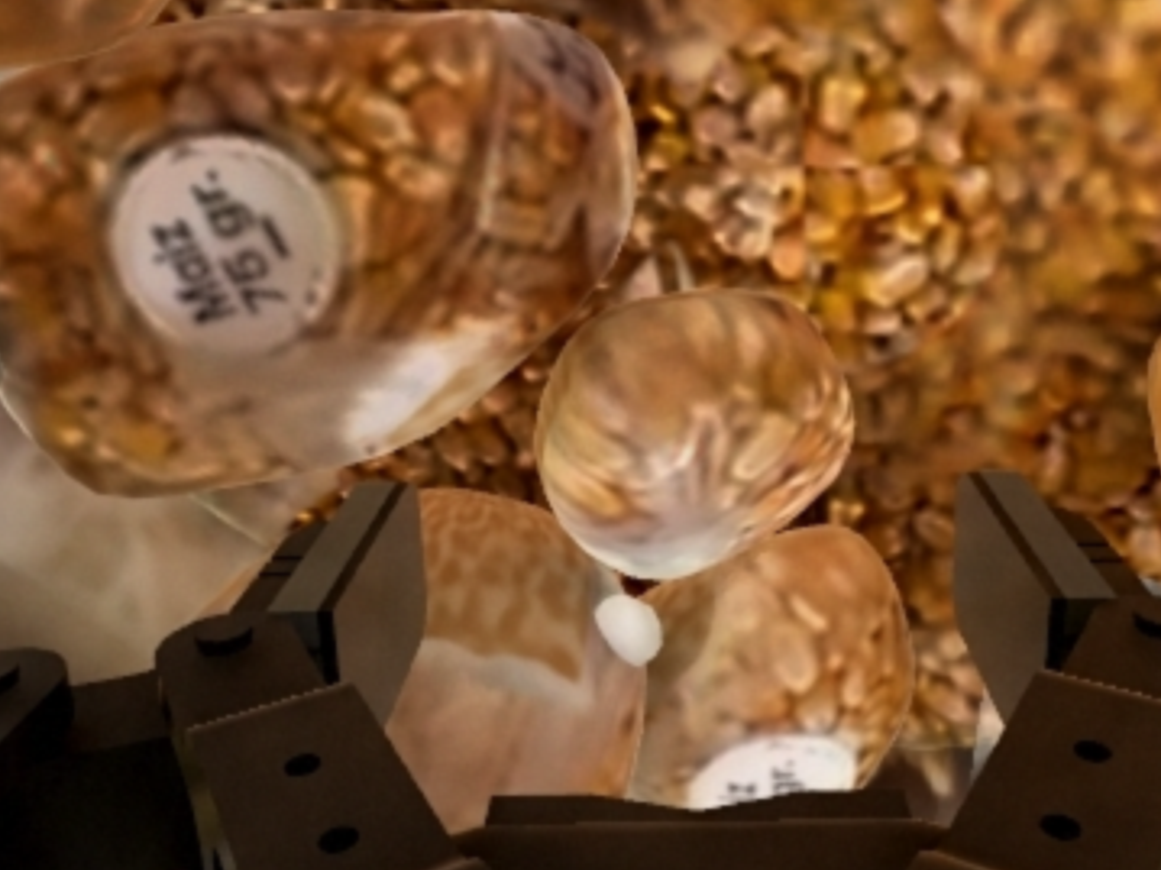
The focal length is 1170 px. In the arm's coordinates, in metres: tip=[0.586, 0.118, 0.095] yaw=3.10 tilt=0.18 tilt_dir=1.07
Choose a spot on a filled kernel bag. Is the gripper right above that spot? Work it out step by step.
Filled kernel bag: at (719, 428)
Going straight down, the gripper lands at: (703, 420)
Error right in the image: about 0.002 m
Error up in the image: about -0.002 m
Image right, in the arm's axes = (cos(yaw), sin(yaw)) = (cos(3.10), sin(3.10)) = (-0.999, 0.042)
Image up, in the arm's axes = (-sin(yaw), cos(yaw)) = (-0.042, -0.999)
Move = error right * image right + error up * image up = 0.002 * (-0.999, 0.042) + (-0.002) * (-0.042, -0.999) = (-0.002, 0.002) m
New position = tip + move = (0.586, 0.118) + (-0.002, 0.002) = (0.584, 0.120) m
Distance to move = sqrt((-0.002)^2 + 0.002^2) = 0.003 m
Lined up (within 0.02 m)? 0.003 < 0.02, so yes
